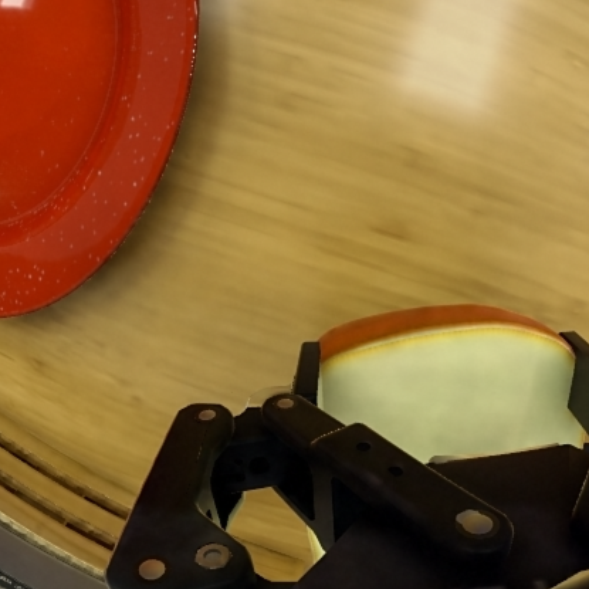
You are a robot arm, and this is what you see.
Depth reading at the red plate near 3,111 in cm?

20.0

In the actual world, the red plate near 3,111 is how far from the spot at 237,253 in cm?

14.7

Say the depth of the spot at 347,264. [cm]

20.8

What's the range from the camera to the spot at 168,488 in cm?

8.3

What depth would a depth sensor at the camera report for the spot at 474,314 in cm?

13.8

